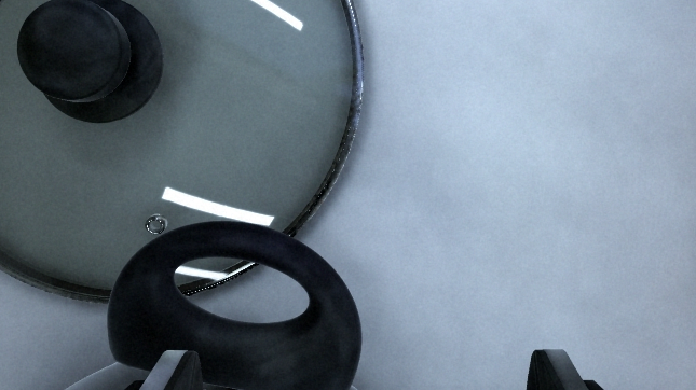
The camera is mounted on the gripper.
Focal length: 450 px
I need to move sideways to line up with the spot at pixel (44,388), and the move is 17.3 cm to the left.
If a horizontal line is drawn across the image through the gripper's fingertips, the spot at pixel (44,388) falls below it.
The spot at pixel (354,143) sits 14.2 cm from the gripper's fingertips.
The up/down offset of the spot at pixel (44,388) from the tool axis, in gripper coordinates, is 10.7 cm down.
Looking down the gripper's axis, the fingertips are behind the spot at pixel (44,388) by 9.8 cm.
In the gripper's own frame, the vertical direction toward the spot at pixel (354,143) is up.
